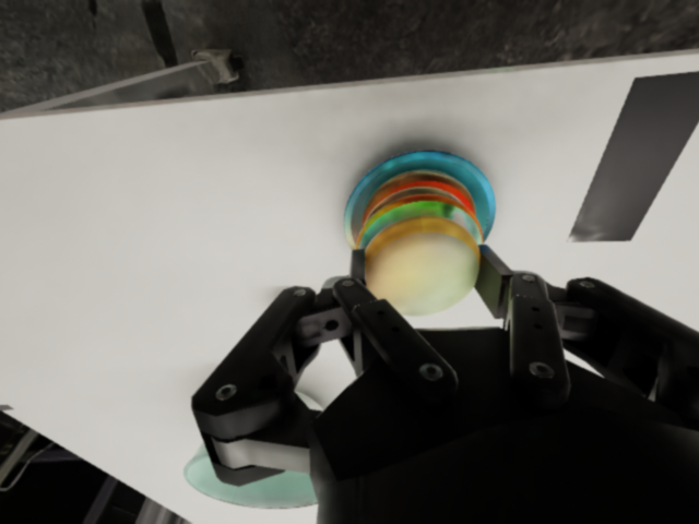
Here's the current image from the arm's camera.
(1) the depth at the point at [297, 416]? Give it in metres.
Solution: 0.078 metres.
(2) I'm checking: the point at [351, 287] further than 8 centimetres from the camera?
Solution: Yep.
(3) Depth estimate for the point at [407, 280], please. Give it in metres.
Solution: 0.154 metres.
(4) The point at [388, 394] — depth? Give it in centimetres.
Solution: 7.4 centimetres.
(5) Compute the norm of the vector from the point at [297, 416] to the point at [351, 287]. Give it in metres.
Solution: 0.052 metres.
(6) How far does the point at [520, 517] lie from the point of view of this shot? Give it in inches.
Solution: 1.3 inches.
